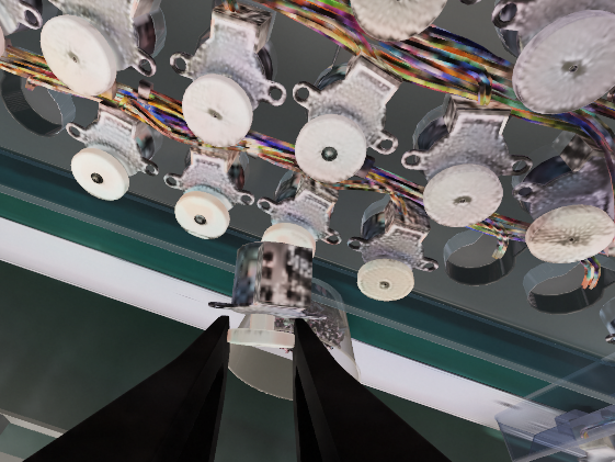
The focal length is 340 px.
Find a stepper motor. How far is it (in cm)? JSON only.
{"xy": [262, 296], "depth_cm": 8.9}
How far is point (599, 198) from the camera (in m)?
0.106
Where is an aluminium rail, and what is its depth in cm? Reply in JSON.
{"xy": [66, 265], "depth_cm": 23.8}
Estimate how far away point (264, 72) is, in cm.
10.3
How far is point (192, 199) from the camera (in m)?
0.129
